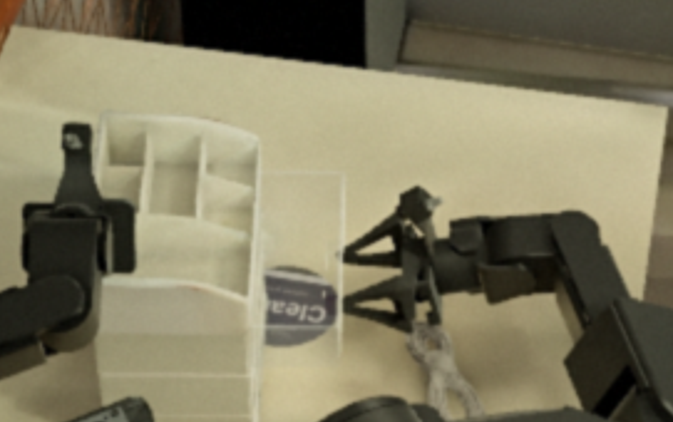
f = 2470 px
Please estimate how far the surface at column 68, row 202 lies from the surface at column 589, row 249. (Unit: metres)
approximately 0.51 m
Quick check: how far is the surface at column 413, row 251 from the surface at column 88, row 197? (Unit: metres)
approximately 0.35 m
Give me the range from the camera to the surface at column 88, row 197. (Unit: metres)
approximately 2.27 m
